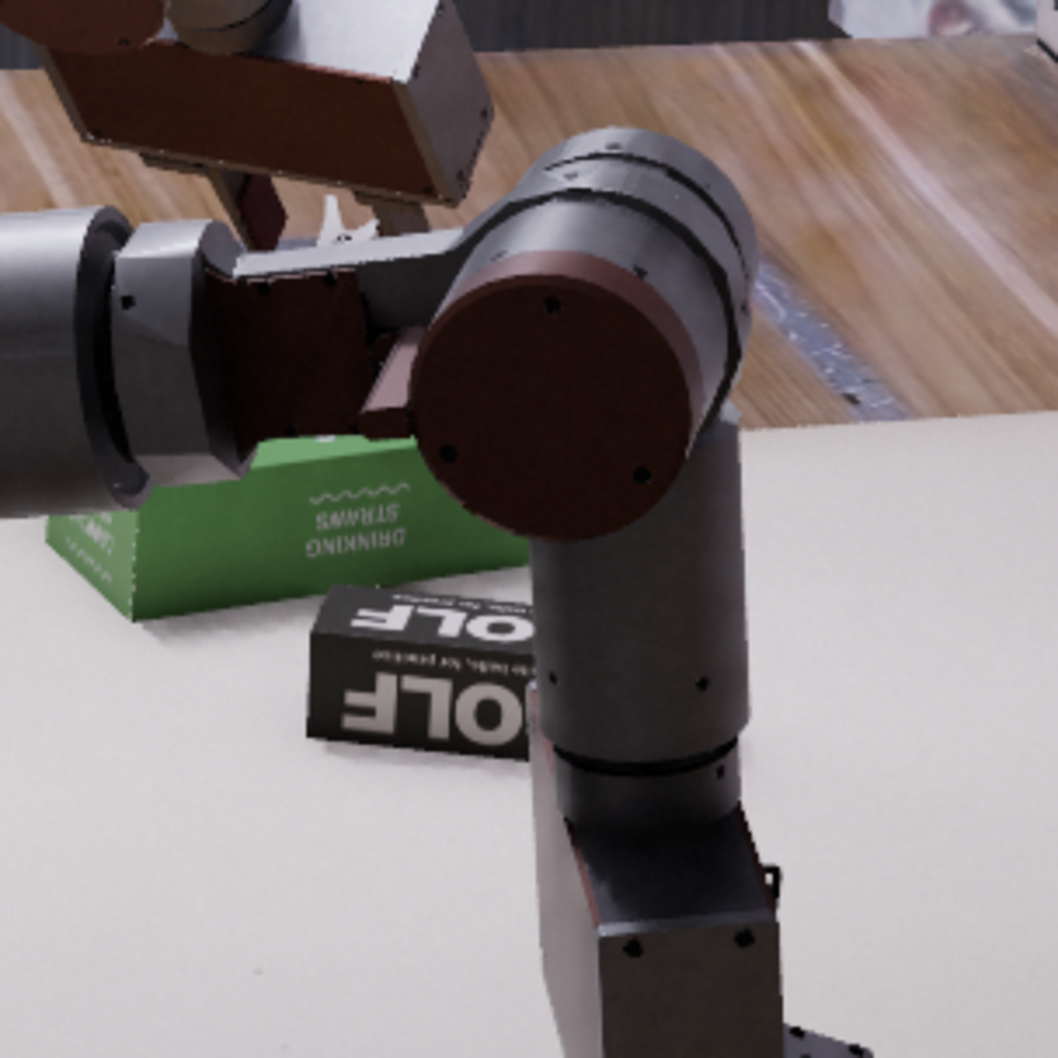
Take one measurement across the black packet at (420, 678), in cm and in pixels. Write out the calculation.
Real span: about 5.1 cm
Edge pixels: (414, 747), (429, 595)
Span in the image = sqrt((429 - 414)^2 + (747 - 595)^2) = 153 px
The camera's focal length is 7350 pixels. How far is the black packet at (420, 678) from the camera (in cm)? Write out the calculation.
Depth = focal length * real span / span in the image = 7350 * 5.1 / 153 = 245.0 cm
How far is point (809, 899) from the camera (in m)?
2.249
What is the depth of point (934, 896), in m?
2.255
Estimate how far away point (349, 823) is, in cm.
228.5
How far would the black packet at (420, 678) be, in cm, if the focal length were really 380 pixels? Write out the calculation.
Depth = focal length * real span / span in the image = 380 * 5.1 / 153 = 12.7 cm
